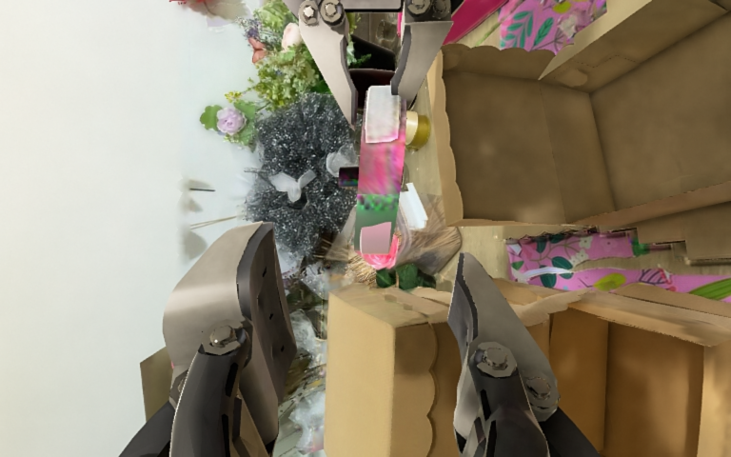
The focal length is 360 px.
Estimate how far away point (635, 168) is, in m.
0.335
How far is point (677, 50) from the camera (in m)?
0.307
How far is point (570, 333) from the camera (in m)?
0.289
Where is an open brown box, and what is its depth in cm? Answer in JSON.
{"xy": [580, 145], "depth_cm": 35.1}
